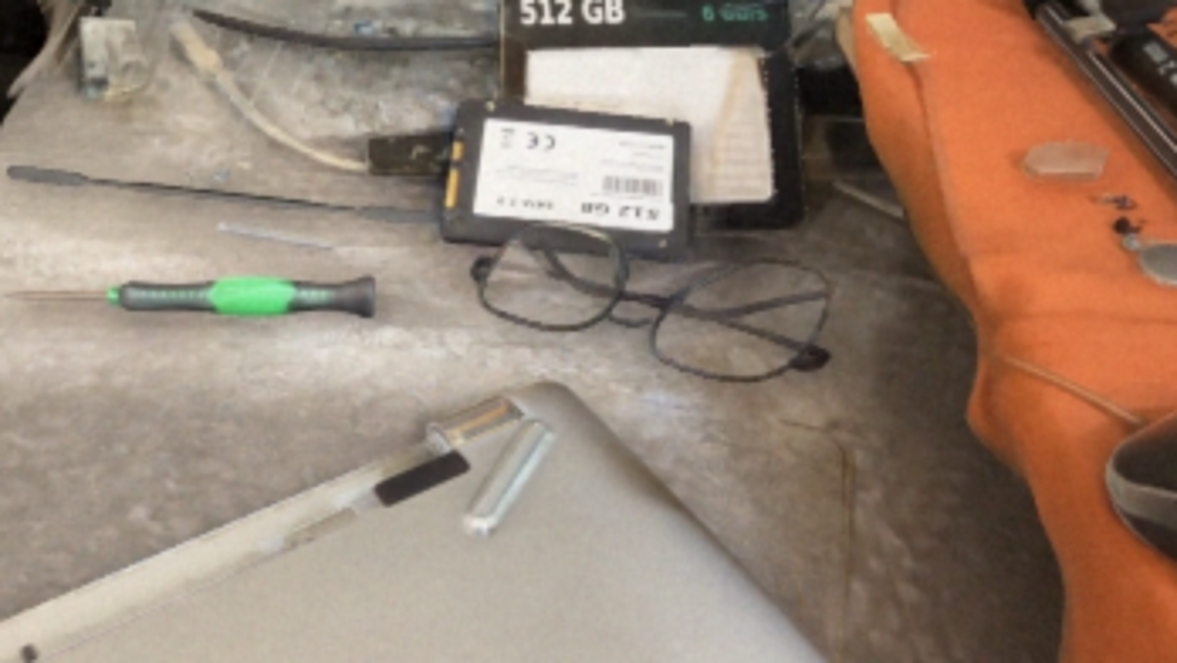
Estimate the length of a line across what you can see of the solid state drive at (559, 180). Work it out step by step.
Physical size ≈ 9.8 cm
Edges: (450, 169), (689, 194)
Size in pixels = √((689 − 450)² + (194 − 169)²) = 240 px
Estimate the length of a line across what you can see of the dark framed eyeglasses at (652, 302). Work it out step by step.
Physical size ≈ 13.1 cm
Edges: (470, 271), (818, 331)
Size in pixels = √((818 − 470)² + (331 − 271)²) = 353 px
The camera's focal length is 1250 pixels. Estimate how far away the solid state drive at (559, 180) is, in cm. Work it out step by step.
Distance from the camera = focal length × physical size / size in pixels = 1250 × 9.8 / 240 = 51.0 cm
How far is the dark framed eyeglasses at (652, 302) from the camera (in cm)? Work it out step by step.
Distance from the camera = focal length × physical size / size in pixels = 1250 × 13.1 / 353 = 46.4 cm
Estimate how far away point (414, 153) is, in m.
0.53
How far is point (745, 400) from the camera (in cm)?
44.0
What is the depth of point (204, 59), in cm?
54.0
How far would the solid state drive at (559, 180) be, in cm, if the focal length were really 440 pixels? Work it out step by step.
Distance from the camera = focal length × physical size / size in pixels = 440 × 9.8 / 240 = 18.0 cm
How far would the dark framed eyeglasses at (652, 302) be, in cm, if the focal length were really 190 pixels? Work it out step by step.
Distance from the camera = focal length × physical size / size in pixels = 190 × 13.1 / 353 = 7.1 cm
